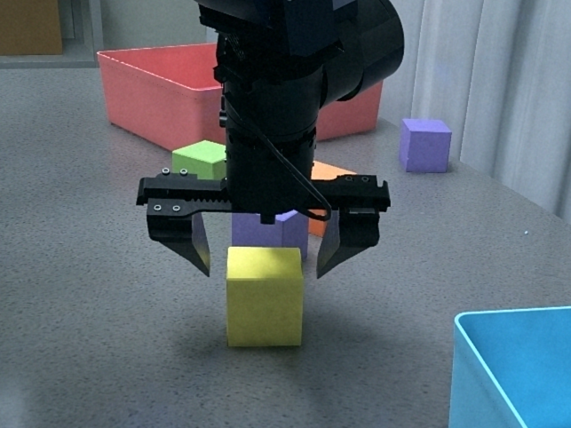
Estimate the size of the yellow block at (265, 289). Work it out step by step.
True size: about 7.8 cm
Edges: (265, 247), (265, 346)
Size in pixels = 346 - 247 = 99 px
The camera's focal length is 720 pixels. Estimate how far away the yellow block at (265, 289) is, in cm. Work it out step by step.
Depth = focal length * true size / size in pixels = 720 * 7.8 / 99 = 56.7 cm
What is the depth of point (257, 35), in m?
0.388
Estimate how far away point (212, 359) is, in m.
0.536
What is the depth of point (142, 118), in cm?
96.4
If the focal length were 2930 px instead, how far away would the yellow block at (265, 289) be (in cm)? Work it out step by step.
Depth = focal length * true size / size in pixels = 2930 * 7.8 / 99 = 230.8 cm
